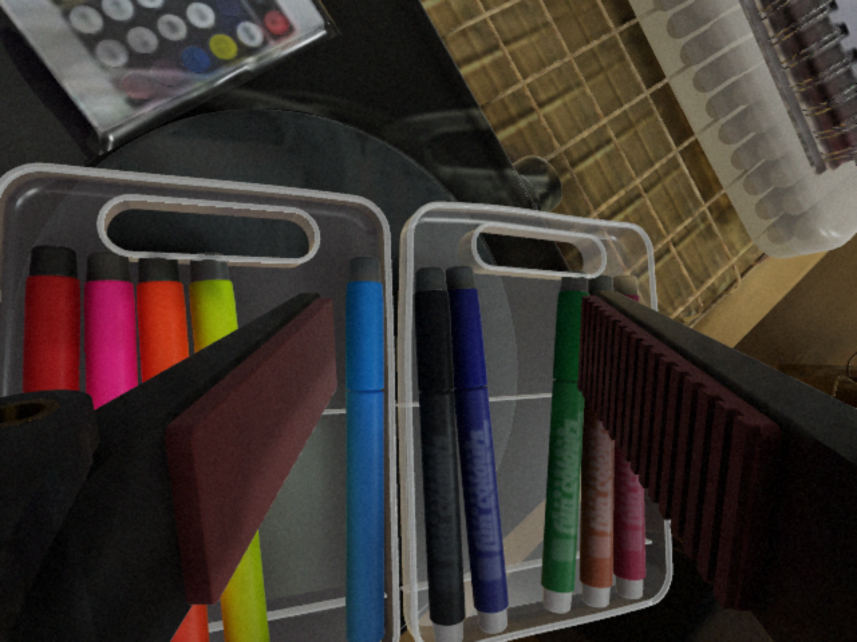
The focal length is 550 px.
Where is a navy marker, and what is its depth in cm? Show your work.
Pixel: (466, 413)
Edge pixels: (470, 388), (494, 633)
Span in the image = sqrt((494 - 470)^2 + (633 - 388)^2) = 246 px
True span ≈ 7.9 cm
Depth = focal length * true span / span in the image = 550 * 7.9 / 246 = 17.7 cm
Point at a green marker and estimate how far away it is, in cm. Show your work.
Pixel: (561, 573)
Edge pixels: (556, 612), (568, 380)
Span in the image = sqrt((568 - 556)^2 + (612 - 380)^2) = 232 px
True span ≈ 7.9 cm
Depth = focal length * true span / span in the image = 550 * 7.9 / 232 = 18.7 cm
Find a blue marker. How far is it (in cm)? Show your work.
Pixel: (366, 512)
Edge pixels: (345, 515), (384, 515)
Span in the image = 384 - 345 = 39 px
True span ≈ 1.2 cm
Depth = focal length * true span / span in the image = 550 * 1.2 / 39 = 16.9 cm
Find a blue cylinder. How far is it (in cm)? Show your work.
Pixel: (363, 304)
Edge pixels: (364, 255), (364, 390)
Span in the image = 390 - 255 = 135 px
True span ≈ 4.1 cm
Depth = focal length * true span / span in the image = 550 * 4.1 / 135 = 16.7 cm
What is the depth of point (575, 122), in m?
0.300
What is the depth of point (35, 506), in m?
0.033
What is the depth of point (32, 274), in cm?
13.5
